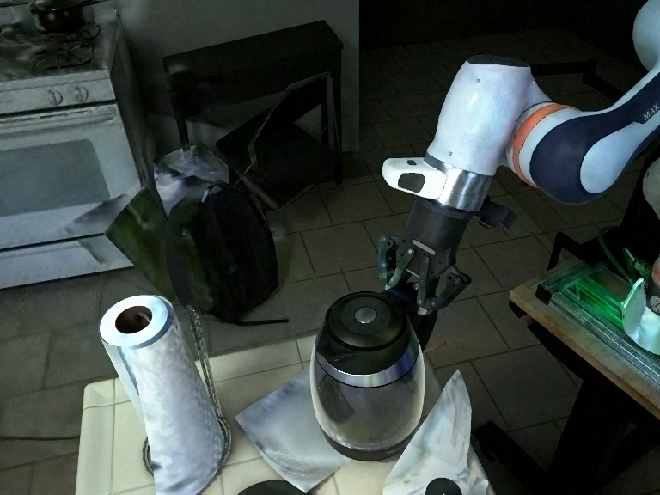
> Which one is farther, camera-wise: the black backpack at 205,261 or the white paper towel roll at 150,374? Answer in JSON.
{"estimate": "black backpack"}
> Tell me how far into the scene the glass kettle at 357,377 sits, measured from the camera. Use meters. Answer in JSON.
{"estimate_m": 0.70}
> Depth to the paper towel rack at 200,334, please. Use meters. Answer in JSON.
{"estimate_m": 0.77}
